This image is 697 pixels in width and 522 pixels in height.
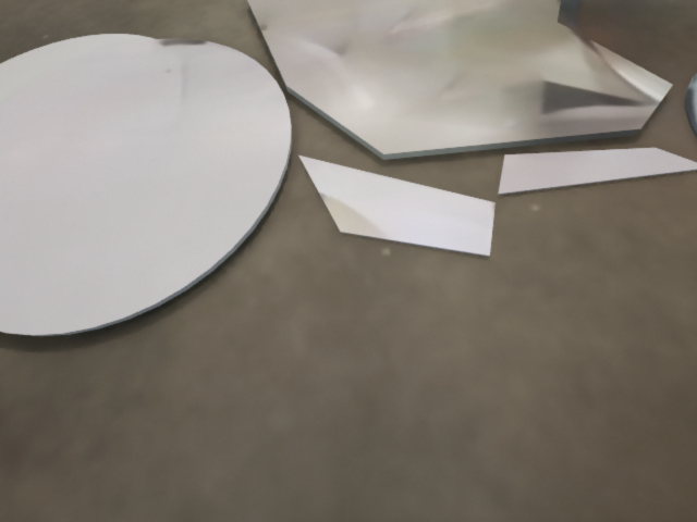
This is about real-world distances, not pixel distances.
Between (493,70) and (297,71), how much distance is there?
0.117m

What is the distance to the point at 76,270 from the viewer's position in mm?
139

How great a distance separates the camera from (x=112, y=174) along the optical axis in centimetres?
16.1

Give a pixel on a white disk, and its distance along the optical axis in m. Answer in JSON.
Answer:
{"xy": [150, 191], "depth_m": 0.154}

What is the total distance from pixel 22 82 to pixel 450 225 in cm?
30.1

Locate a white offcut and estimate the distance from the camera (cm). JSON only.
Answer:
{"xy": [524, 166], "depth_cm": 14.9}

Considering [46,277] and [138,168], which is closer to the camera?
[46,277]

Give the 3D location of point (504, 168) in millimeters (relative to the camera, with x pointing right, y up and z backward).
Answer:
(79, 47, -149)

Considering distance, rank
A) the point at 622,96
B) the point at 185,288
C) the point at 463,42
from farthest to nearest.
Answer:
the point at 463,42, the point at 622,96, the point at 185,288

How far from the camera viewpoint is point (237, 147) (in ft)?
0.530

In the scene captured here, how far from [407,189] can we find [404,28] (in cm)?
12.6

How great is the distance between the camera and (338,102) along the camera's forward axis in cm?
17.2

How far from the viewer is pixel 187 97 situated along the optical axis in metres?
0.181

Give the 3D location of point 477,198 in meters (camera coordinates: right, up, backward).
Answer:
(0.063, 0.031, -0.144)

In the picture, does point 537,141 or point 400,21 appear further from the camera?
point 400,21

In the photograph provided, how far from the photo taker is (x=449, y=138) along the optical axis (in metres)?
0.155

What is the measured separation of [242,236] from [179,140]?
0.077m

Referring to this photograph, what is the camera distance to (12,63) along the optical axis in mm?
215

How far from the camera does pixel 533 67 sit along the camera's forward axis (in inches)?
6.73
